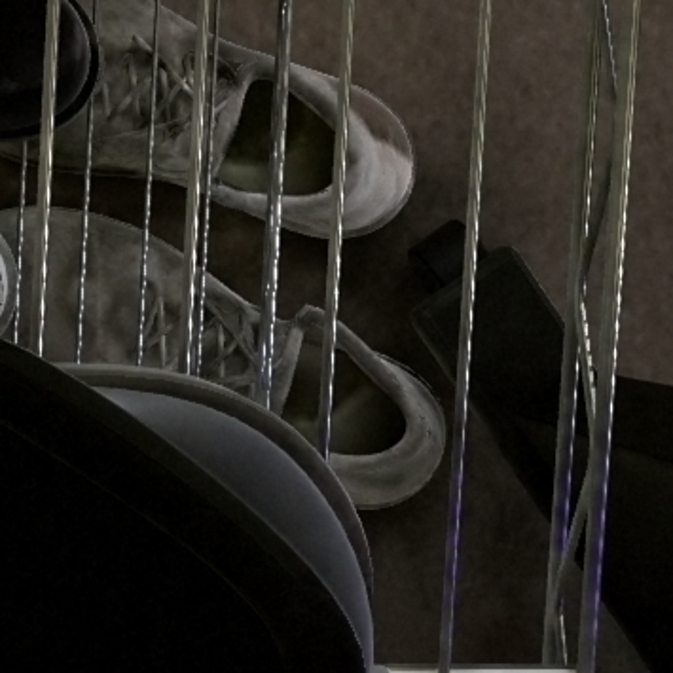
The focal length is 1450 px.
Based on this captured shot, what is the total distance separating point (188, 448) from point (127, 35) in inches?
24.34

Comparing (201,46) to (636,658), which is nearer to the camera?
(201,46)

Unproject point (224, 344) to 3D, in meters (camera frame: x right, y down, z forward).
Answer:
(-0.061, 0.004, 0.791)

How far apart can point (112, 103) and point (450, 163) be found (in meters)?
0.231

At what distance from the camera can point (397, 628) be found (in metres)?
0.915

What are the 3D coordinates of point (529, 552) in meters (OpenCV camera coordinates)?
(0.124, 0.139, 0.932)

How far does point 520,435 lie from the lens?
862mm

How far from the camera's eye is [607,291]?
0.319 m

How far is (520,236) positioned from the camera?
0.923 m

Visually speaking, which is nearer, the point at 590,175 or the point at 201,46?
the point at 201,46

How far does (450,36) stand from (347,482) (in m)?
0.289

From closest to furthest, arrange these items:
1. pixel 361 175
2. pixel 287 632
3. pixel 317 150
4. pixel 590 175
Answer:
pixel 287 632, pixel 590 175, pixel 361 175, pixel 317 150

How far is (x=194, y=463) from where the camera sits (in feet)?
0.676

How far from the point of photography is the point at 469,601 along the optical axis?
3.032 ft

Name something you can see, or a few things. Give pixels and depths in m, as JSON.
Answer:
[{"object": "wire shoe rack", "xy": [588, 112], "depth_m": 0.339}]

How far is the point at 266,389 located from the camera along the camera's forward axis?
74.0cm

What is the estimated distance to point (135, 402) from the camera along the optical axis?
0.770 ft

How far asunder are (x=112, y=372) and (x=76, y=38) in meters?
0.420
